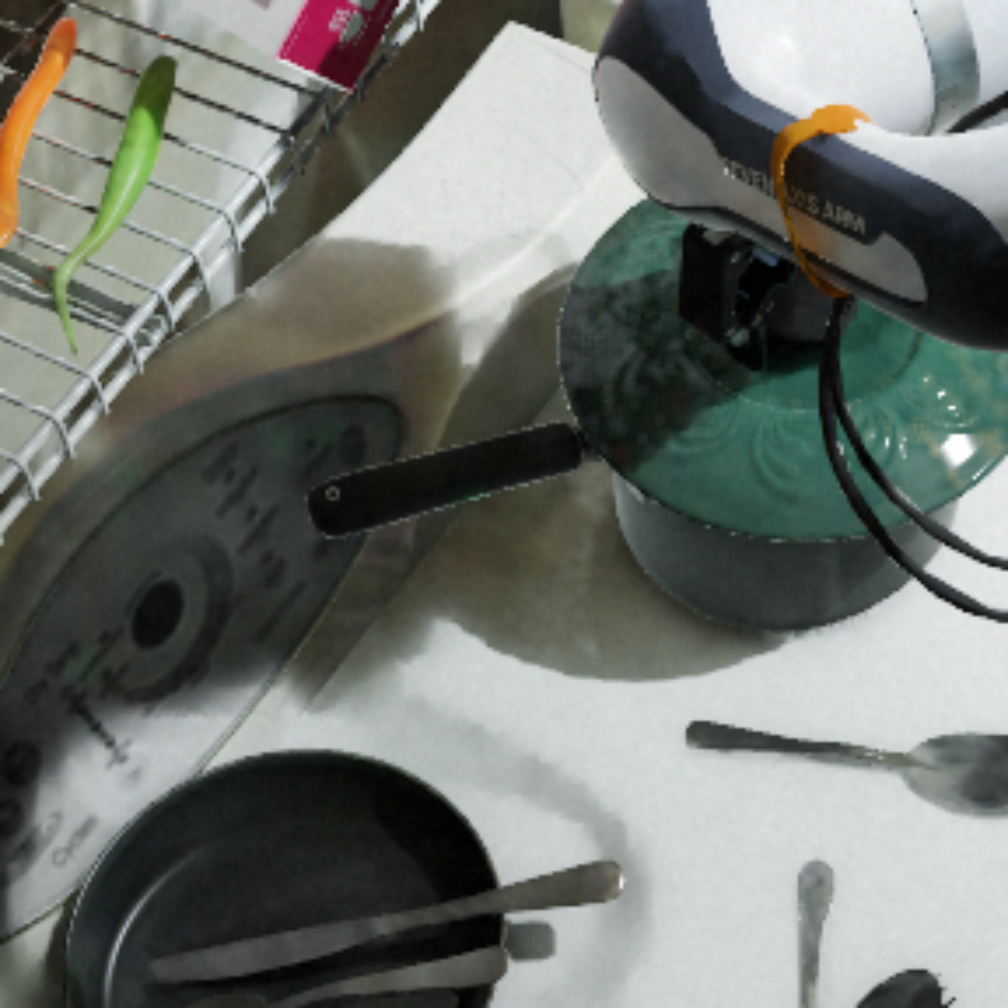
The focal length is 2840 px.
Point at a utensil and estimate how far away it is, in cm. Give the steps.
Position in the image: (204, 967)
Endpoints: (144, 973), (622, 877)
Apparent size = √((622 − 144)² + (973 − 877)²) = 488 px
Real size ≈ 23.3 cm
Distance = focal length × real size / apparent size = 2840 × 23.3 / 488 = 135.6 cm
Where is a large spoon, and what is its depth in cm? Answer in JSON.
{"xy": [995, 768], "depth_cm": 138.4}
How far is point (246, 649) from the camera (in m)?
1.413
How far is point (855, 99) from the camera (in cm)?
107.6
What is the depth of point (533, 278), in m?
1.527
